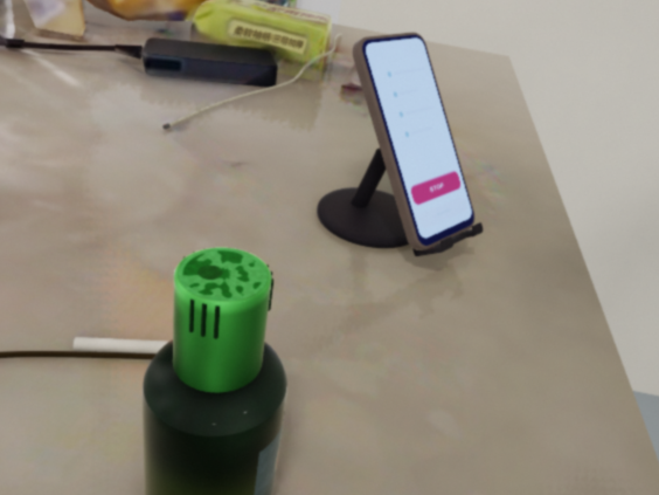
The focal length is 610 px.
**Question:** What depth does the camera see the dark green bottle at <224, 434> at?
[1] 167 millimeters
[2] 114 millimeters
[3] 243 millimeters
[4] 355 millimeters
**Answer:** [3] 243 millimeters

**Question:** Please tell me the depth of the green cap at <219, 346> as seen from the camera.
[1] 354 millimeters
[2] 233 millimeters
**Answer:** [2] 233 millimeters

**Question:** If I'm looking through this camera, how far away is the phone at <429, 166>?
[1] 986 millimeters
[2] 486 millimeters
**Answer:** [2] 486 millimeters

